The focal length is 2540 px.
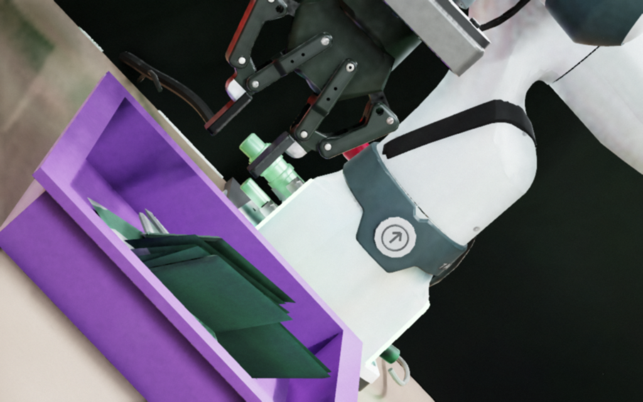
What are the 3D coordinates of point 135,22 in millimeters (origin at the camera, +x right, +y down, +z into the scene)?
(-166, -160, 2272)

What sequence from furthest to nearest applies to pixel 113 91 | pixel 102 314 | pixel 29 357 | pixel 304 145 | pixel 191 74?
pixel 191 74, pixel 113 91, pixel 304 145, pixel 102 314, pixel 29 357

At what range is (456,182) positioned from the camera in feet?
6.670

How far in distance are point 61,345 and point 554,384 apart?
0.843m

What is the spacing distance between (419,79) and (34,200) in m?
0.710

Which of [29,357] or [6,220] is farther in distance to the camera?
[6,220]

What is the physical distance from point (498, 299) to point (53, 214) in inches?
30.68

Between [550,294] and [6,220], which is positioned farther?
[550,294]

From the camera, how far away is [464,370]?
7.709 ft

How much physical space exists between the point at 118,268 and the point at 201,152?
0.665m

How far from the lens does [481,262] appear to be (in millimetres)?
2329

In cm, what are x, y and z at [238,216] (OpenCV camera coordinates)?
(-6.4, 1.2, 196.3)

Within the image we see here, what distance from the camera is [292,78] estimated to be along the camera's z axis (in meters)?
2.284

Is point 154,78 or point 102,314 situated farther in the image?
point 154,78

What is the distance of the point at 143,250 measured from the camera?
1.750 metres

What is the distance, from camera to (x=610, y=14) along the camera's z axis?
181.2 centimetres

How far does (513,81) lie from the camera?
201.7 cm

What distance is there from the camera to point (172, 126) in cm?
229.1

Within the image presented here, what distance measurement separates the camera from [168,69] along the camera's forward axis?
228.4 cm

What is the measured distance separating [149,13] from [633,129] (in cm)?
48.8

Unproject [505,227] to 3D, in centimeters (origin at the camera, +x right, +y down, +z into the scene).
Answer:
(16.8, 2.4, 232.3)

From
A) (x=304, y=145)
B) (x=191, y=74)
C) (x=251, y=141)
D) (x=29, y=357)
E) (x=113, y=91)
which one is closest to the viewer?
(x=29, y=357)

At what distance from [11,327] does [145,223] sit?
0.857 feet
